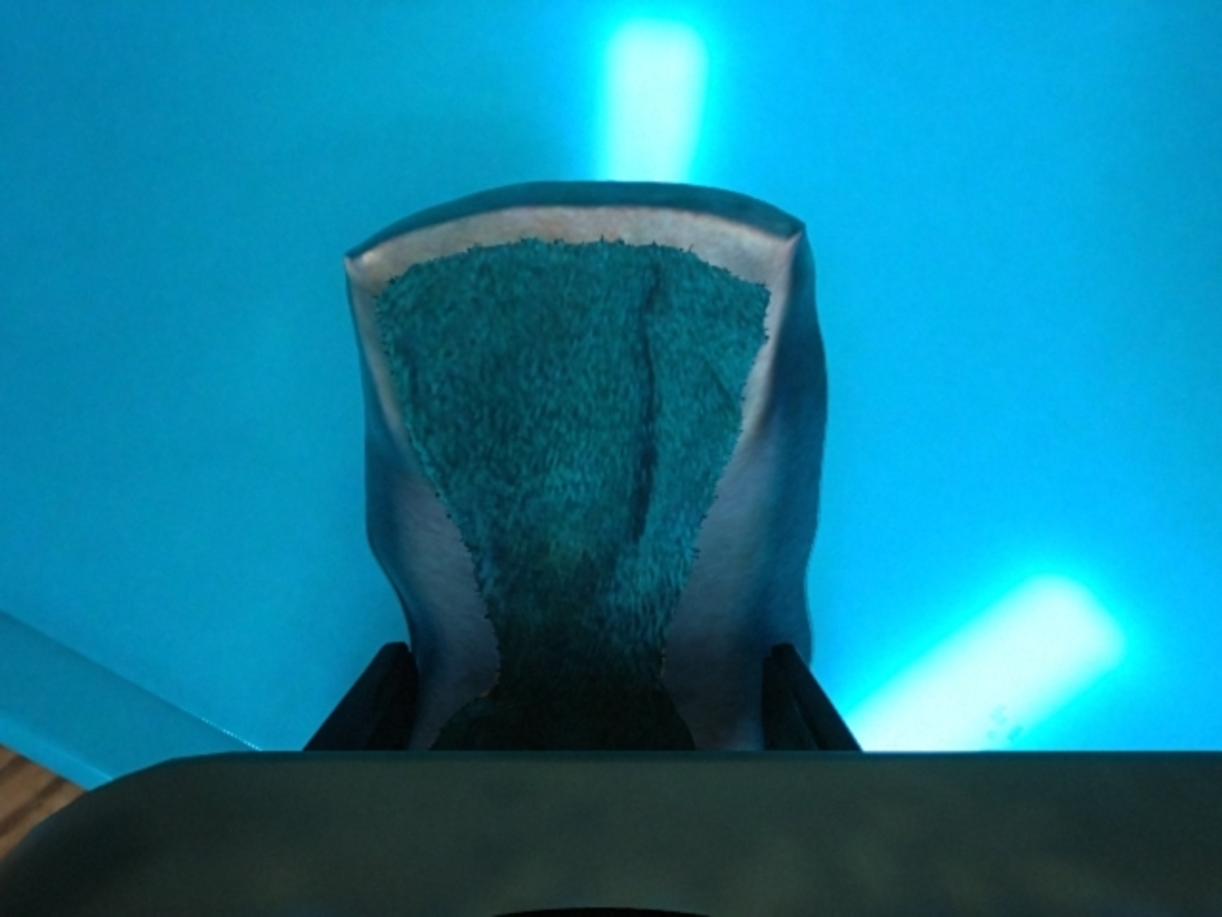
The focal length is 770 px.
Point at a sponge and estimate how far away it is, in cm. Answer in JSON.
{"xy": [547, 461], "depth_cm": 9.5}
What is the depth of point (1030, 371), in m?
0.16
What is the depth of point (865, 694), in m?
0.17
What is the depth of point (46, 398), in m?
0.16
